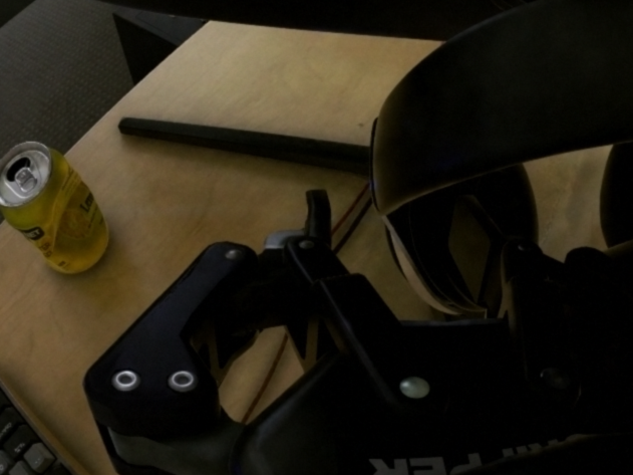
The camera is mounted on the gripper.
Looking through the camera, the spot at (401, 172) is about 5.9 inches away.
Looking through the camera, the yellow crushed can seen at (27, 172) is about 11.5 inches away.
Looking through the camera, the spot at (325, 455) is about 2.7 inches away.
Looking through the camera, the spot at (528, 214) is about 10.2 inches away.
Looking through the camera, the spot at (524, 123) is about 4.3 inches away.
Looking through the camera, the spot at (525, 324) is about 3.5 inches away.
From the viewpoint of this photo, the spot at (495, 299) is 5.2 inches away.
